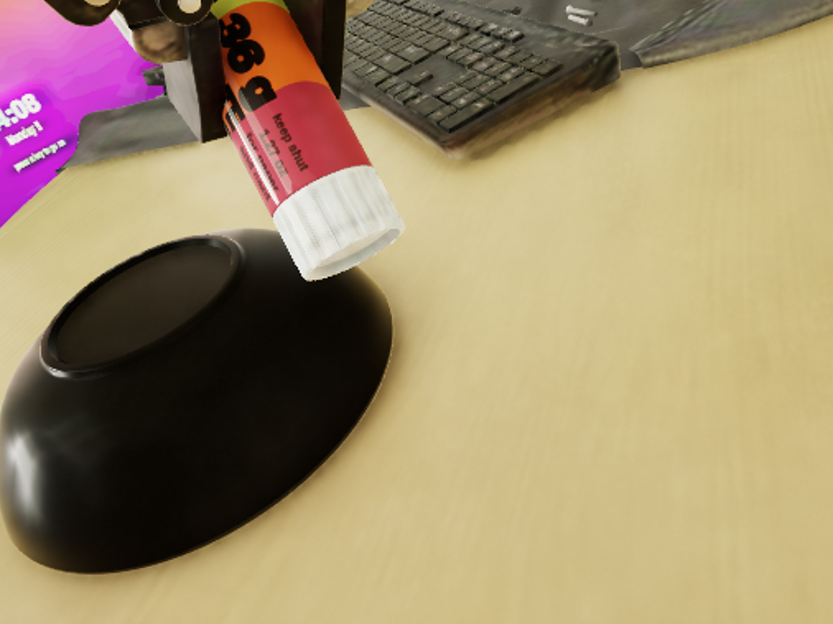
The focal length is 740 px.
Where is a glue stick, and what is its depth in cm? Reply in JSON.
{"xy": [283, 86], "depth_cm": 18.2}
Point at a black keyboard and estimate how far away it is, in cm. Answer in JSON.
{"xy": [405, 61], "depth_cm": 61.0}
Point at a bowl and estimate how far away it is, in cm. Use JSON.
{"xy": [180, 458], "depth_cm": 28.3}
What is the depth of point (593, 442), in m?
0.27
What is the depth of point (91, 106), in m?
0.83
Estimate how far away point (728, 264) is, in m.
0.33
